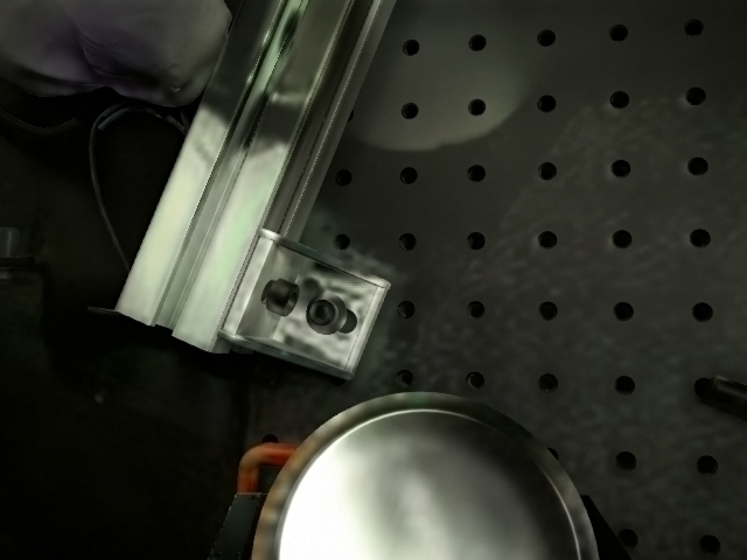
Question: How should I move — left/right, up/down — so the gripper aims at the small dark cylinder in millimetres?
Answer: Right: 103 millimetres, up: 2 millimetres

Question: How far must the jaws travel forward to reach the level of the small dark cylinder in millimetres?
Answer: Approx. 78 millimetres

